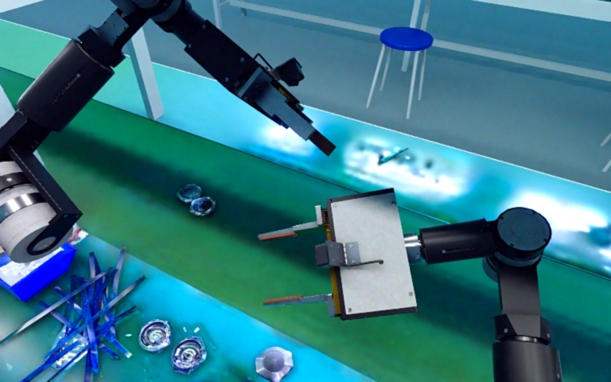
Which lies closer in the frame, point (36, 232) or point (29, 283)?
point (36, 232)

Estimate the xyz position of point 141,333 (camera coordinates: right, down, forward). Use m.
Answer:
(-0.254, 0.219, 0.600)

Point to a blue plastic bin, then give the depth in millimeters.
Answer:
[33, 278], 640 millimeters

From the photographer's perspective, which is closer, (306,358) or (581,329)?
(306,358)

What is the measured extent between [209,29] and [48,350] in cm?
53.1

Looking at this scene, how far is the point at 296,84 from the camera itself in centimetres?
47.4

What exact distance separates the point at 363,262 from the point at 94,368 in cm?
42.0

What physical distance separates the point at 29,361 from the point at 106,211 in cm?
31.5

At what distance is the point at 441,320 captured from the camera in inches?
25.16

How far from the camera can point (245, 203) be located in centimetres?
83.4

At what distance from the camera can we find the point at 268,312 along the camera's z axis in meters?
0.644

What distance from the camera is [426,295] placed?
67.3 centimetres

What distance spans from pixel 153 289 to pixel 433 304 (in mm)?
479

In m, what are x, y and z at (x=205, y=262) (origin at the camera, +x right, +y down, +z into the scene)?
(-0.185, 0.132, 0.718)

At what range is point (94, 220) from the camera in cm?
79.1

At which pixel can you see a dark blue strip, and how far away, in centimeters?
(95,356), 56.6 centimeters

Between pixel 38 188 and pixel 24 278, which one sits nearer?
pixel 38 188

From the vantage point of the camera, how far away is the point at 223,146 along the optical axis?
3.239 feet

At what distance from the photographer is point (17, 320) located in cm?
62.3
